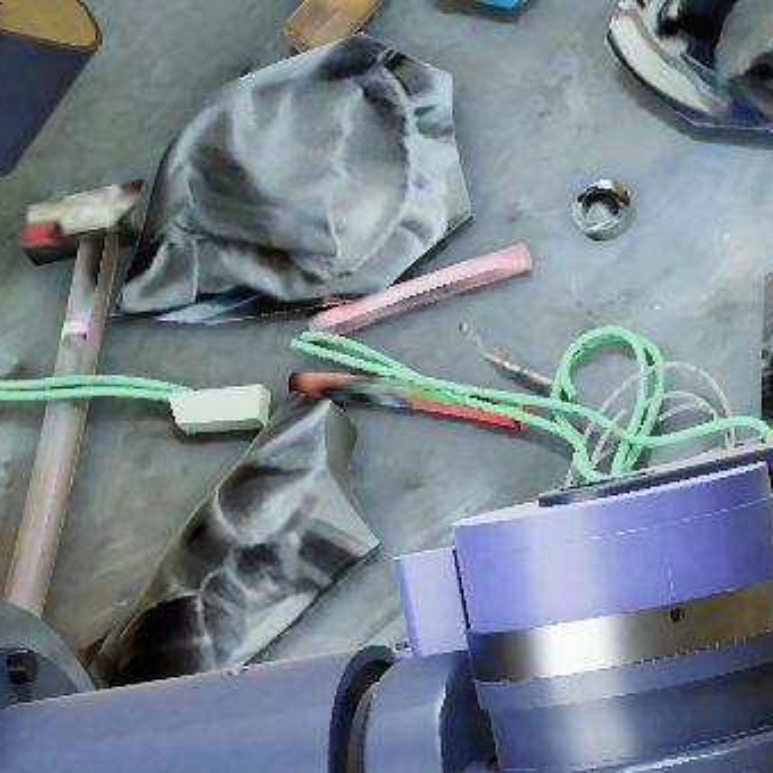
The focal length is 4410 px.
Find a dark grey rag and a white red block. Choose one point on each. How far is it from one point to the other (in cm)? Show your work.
Dark grey rag: pixel (283, 480), depth ~ 202.7 cm
White red block: pixel (94, 235), depth ~ 217.2 cm
Difference across the image ~ 14.8 cm
Depth difference = 217.2 - 202.7 = 14.5 cm
Total distance = sqrt(difference across the image**2 + depth difference**2) = sqrt(14.8**2 + 14.5**2) = 20.7 cm
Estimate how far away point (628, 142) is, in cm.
208.8
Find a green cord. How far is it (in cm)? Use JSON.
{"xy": [189, 403], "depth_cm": 209.1}
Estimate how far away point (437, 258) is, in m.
2.099
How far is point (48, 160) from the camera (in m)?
2.239
